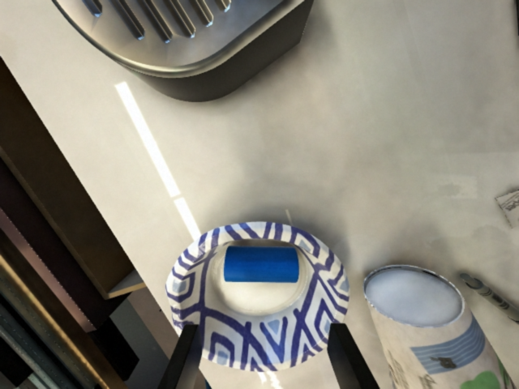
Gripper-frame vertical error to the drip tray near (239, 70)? up by 15.1 cm
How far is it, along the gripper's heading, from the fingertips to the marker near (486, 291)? 5.4 cm
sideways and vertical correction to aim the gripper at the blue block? right by 0.3 cm and up by 1.5 cm
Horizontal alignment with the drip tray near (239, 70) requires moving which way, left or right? left
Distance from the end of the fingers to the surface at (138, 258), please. 14.0 cm
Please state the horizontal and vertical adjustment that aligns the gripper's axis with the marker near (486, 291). right by 22.2 cm and down by 3.4 cm
